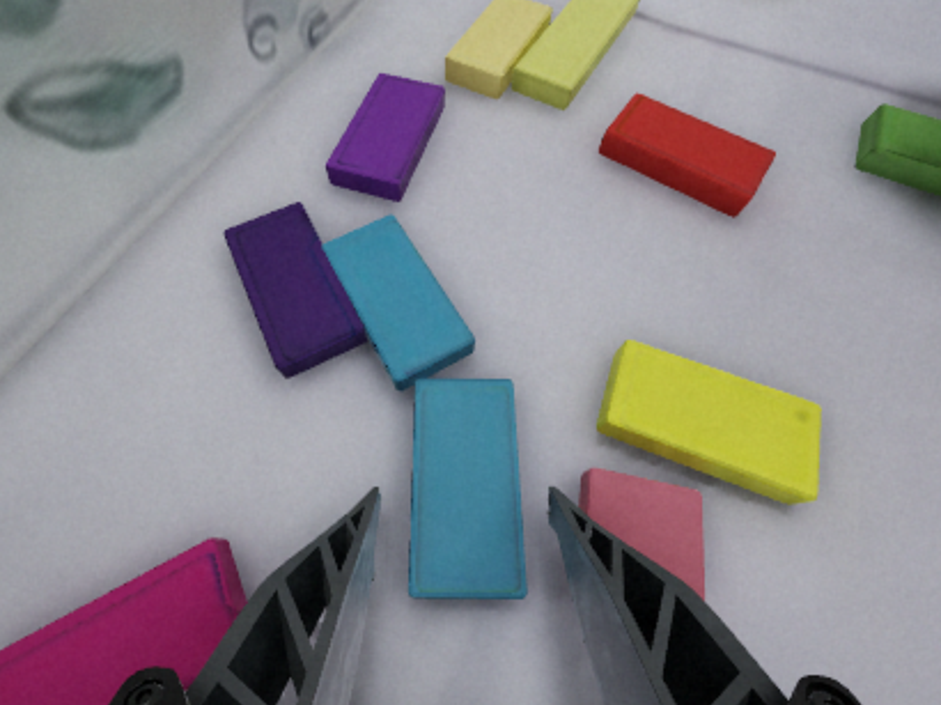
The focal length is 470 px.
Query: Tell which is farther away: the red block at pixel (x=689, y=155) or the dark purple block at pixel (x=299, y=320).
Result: My answer is the red block.
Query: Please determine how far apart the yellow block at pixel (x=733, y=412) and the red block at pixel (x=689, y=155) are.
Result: Roughly 10.5 cm.
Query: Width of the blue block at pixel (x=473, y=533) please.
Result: My estimate is 3.1 cm.
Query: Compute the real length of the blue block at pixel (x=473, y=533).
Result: It's about 5.9 cm long.
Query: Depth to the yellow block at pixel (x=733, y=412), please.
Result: Looks like 14.1 cm.
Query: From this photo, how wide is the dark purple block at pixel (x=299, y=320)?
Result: The dark purple block at pixel (x=299, y=320): about 3.0 cm.
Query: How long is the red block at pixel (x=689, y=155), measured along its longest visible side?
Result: Roughly 6.2 cm at its longest.
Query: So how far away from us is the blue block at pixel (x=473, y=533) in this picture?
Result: It's roughly 12.7 cm from the lens.
